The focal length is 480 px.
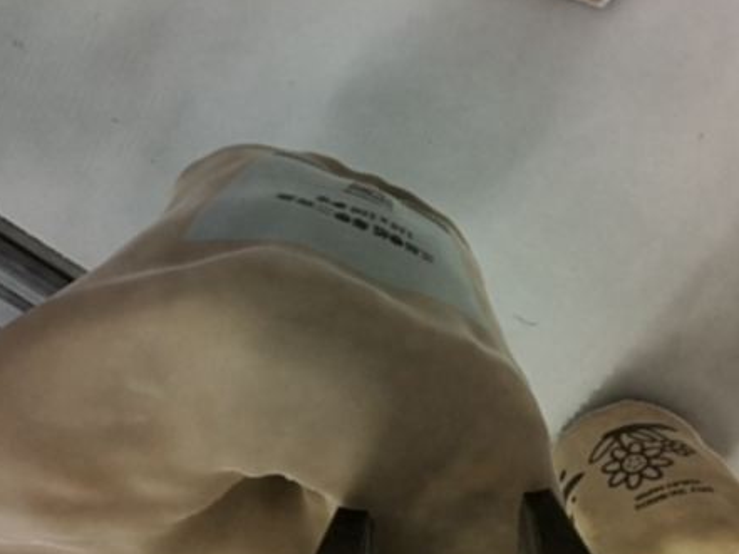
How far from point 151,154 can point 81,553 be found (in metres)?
0.299

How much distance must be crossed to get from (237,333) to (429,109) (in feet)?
0.889

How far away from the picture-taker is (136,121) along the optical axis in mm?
336

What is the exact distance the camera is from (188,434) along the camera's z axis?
78 mm

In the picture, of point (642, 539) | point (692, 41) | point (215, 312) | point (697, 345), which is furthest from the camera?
point (697, 345)

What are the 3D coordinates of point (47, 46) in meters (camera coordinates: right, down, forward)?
(-0.210, -0.153, 0.334)

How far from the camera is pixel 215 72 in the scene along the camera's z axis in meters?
0.321

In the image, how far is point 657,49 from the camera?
0.276 m

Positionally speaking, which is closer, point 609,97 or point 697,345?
point 609,97

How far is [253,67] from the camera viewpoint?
31.7 centimetres

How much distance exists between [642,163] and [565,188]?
0.051 metres

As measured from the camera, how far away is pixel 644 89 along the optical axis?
282 millimetres

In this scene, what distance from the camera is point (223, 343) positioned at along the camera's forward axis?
0.068 meters

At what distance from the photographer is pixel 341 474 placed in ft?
0.250

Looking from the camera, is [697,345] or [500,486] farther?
[697,345]

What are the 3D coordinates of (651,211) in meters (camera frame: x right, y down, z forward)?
(0.187, -0.043, 0.296)

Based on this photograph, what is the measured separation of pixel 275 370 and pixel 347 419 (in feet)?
0.041

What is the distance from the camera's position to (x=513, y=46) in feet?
0.948

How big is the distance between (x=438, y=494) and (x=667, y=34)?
320 mm

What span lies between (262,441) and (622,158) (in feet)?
0.986

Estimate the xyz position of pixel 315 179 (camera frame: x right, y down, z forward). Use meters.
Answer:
(-0.014, -0.026, 0.127)

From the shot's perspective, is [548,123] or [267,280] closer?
[267,280]

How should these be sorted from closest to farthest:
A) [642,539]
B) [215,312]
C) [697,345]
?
[215,312] < [642,539] < [697,345]
